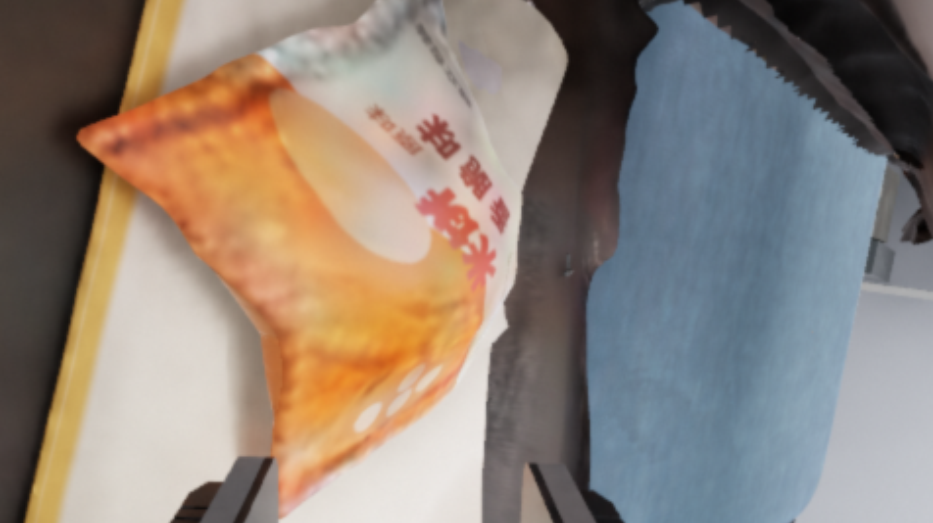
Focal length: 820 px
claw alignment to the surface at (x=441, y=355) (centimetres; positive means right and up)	(1, 1)
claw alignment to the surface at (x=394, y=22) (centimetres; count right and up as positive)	(0, 10)
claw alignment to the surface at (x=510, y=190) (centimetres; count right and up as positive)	(3, 5)
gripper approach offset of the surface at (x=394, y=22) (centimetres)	9
